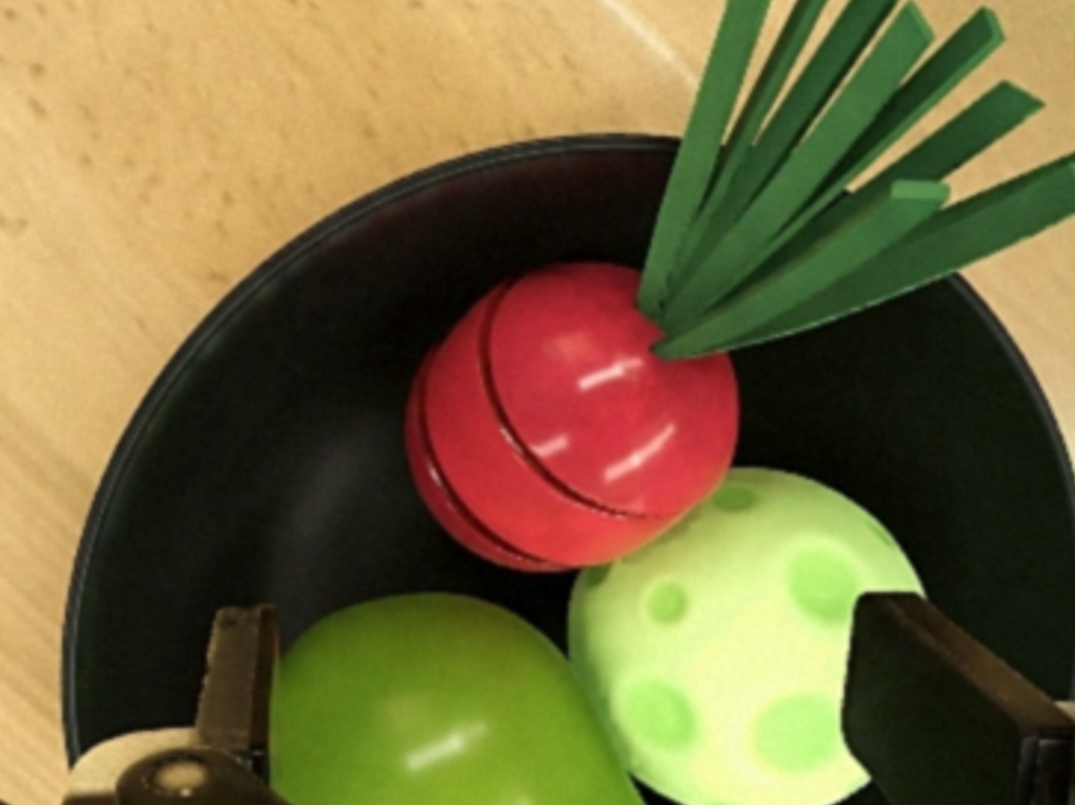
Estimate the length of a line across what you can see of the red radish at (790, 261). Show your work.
Real size: about 8.0 cm
Edges: (630, 513), (935, 36)
Size in the image = sqrt((935 - 630)^2 + (513 - 36)^2) = 566 px
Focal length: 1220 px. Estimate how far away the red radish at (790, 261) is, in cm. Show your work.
Distance from the camera = focal length * real size / size in the image = 1220 * 8.0 / 566 = 17.2 cm
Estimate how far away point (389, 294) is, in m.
0.22
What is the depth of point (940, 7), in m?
0.24
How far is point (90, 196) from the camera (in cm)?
23.3
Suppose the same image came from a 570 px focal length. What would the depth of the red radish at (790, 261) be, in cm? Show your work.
Distance from the camera = focal length * real size / size in the image = 570 * 8.0 / 566 = 8.1 cm
